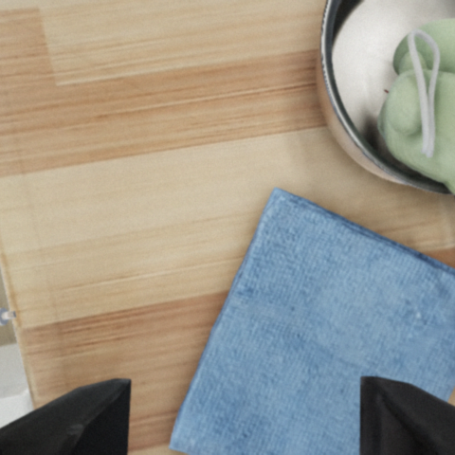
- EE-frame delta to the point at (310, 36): Right by 0.025 m, up by 0.129 m and forward by 0.056 m.
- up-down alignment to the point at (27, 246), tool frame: Up by 0.043 m.
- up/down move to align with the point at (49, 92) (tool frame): Up by 0.103 m.
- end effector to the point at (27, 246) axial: 0.061 m.
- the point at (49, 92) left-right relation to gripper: Left.
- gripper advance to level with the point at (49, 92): 0.052 m.
